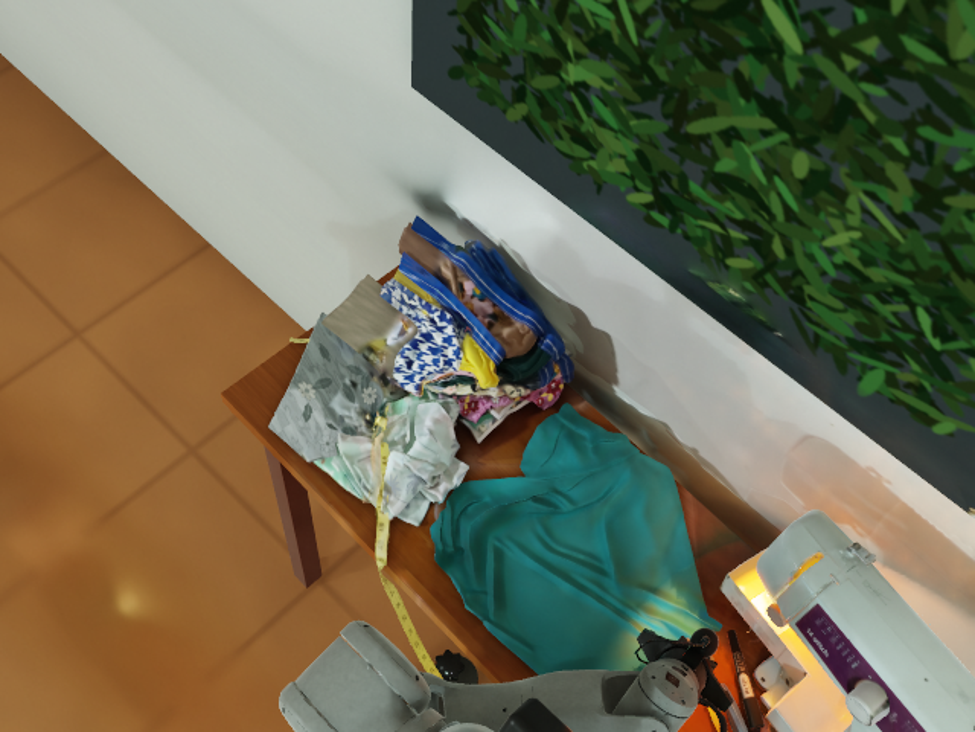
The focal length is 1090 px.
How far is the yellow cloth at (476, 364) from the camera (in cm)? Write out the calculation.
Real span ≈ 7.8 cm
Edges: (463, 346), (493, 387)
Apparent span = √((493 − 463)² + (387 − 346)²) = 51 px
Distance from the camera = focal length × real span ÷ apparent span = 1090 × 7.8 ÷ 51 = 166.7 cm
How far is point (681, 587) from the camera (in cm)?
163.7
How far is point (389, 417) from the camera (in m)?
1.740
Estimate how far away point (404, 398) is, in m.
1.750
